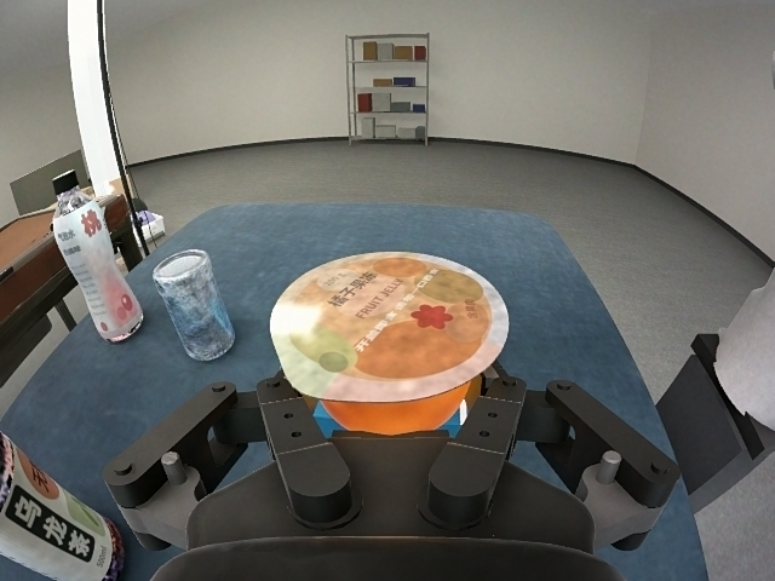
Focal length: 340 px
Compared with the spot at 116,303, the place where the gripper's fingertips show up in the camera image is lower.
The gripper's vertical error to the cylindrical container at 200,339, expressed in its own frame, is 3.5 centimetres down.
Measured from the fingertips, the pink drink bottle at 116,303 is 34.1 centimetres away.
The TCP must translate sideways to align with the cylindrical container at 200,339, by 17.9 centimetres left.
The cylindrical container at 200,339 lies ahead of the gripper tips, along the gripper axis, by 12.3 centimetres.
